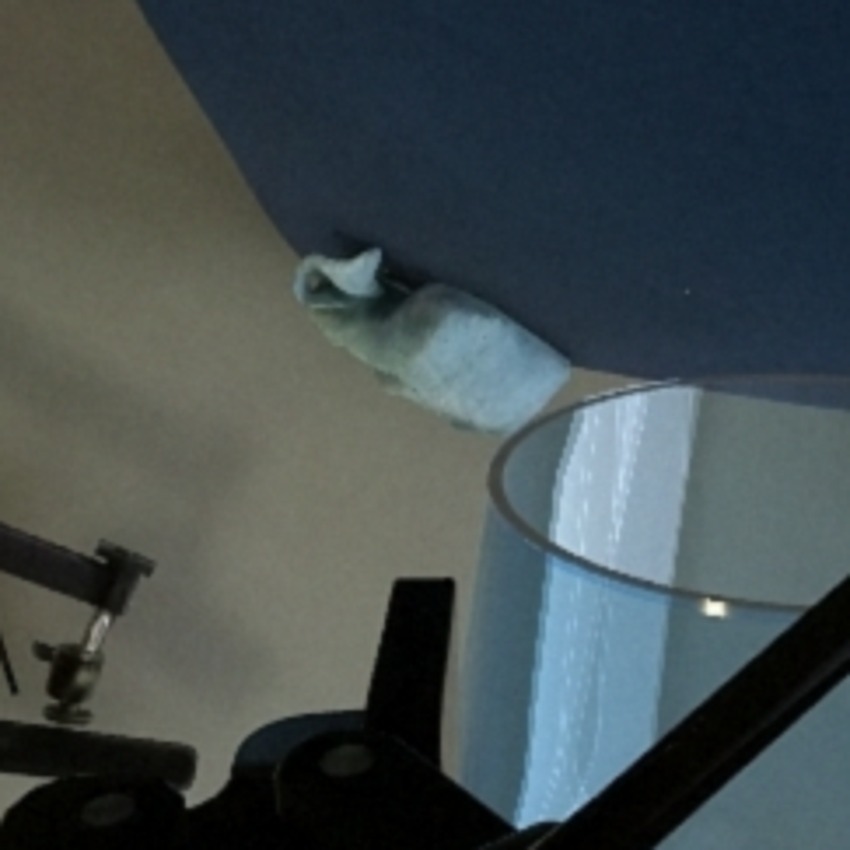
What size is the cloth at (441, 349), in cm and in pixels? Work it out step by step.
Actual size ≈ 14.6 cm
Opposite edges: (294, 272), (545, 404)
Size in pixels = √((545 - 294)² + (404 - 272)²) = 284 px
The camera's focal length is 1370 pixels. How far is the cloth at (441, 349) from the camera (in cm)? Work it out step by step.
Distance = focal length × actual size / size in pixels = 1370 × 14.6 / 284 = 70.4 cm
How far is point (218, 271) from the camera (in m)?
0.94
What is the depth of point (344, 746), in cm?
11.5
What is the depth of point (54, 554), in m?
0.82
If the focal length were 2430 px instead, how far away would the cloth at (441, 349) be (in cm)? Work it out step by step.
Distance = focal length × actual size / size in pixels = 2430 × 14.6 / 284 = 124.9 cm
